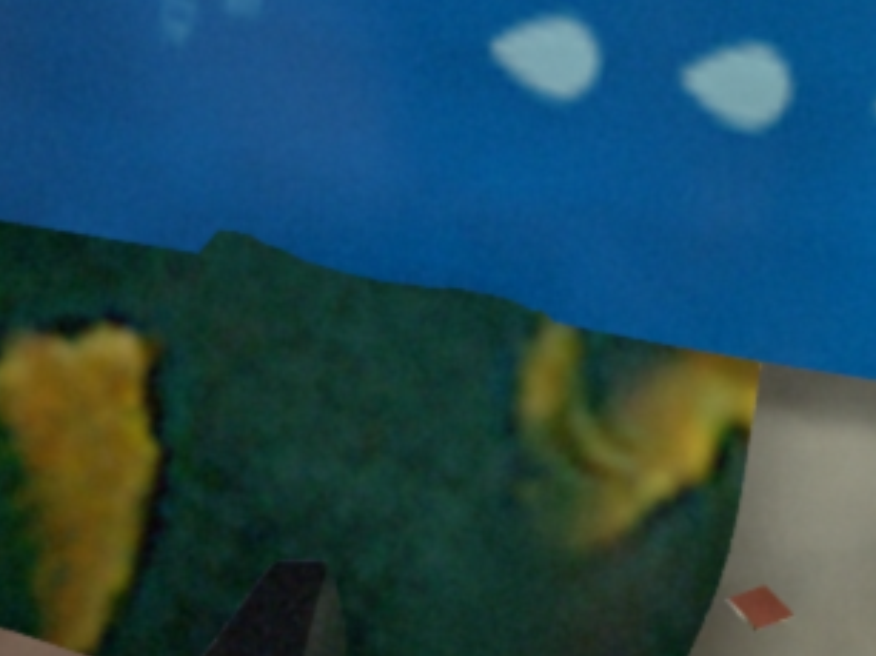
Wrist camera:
Right now, pixel (84, 531) is 4.8 centimeters from the gripper tips.
